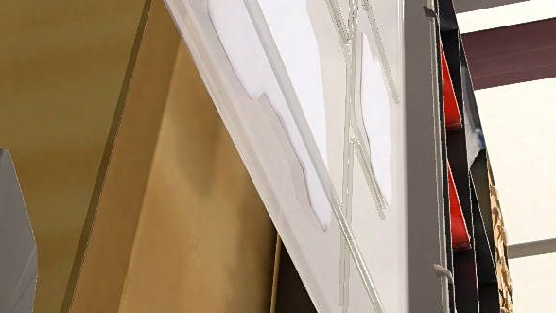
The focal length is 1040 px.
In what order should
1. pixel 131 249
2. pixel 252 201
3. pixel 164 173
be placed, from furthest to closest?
pixel 252 201, pixel 164 173, pixel 131 249

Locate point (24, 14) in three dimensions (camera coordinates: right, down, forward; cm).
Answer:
(-6.7, -3.8, 28.1)

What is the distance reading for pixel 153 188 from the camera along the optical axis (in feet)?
0.720

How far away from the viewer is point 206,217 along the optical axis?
9.76 inches

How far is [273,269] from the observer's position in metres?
0.295

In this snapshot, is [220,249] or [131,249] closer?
[131,249]

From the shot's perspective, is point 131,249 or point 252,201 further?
point 252,201

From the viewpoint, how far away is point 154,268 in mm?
213

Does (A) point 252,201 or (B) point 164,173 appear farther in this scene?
(A) point 252,201

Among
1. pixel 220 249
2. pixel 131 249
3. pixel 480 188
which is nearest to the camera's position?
pixel 131 249

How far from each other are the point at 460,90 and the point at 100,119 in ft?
0.599

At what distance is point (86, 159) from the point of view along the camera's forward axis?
0.230 m

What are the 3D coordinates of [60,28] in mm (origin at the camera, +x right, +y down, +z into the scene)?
(-56, -33, 270)

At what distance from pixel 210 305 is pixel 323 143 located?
0.064 meters

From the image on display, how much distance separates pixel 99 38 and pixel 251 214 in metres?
0.062

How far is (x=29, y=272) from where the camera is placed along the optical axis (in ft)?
0.302

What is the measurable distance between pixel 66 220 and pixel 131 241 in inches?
0.76

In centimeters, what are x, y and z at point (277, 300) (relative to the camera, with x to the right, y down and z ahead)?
(0.0, 3.9, 28.1)

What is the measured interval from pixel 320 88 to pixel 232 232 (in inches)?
2.95

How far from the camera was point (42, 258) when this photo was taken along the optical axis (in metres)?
0.213

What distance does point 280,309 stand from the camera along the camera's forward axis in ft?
0.915

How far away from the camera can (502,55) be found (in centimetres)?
176.0
